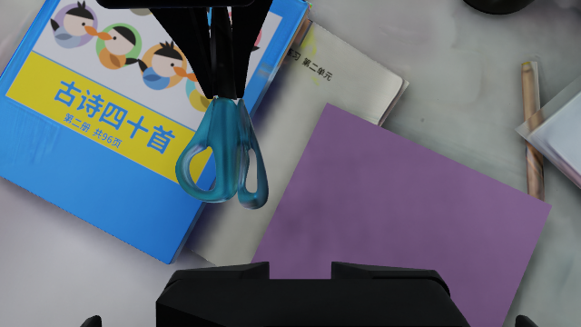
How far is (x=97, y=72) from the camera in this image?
0.320m

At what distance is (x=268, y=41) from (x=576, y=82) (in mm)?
222

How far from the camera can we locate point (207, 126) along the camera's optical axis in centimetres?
23.9

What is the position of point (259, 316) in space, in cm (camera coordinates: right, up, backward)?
(-0.7, -3.5, -10.2)

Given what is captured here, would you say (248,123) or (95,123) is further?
(95,123)

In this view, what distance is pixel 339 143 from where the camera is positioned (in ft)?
1.056

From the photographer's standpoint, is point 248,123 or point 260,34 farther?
point 260,34

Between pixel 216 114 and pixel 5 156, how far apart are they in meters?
0.178

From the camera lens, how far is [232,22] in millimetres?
196

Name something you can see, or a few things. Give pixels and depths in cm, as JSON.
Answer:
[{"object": "blue handled scissors", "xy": [229, 142], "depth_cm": 24.0}, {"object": "light brown pen", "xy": [528, 104], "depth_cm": 33.9}]

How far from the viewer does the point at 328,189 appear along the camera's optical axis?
0.318 meters

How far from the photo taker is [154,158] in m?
0.310

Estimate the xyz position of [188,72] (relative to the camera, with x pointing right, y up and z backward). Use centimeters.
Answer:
(-7.2, 6.4, -31.7)

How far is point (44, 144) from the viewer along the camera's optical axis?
0.315m

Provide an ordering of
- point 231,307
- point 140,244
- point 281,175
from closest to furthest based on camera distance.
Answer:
point 231,307, point 140,244, point 281,175

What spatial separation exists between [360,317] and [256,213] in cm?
23.0

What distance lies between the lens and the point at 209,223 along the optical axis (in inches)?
12.70

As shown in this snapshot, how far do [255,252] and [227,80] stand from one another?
0.136 meters
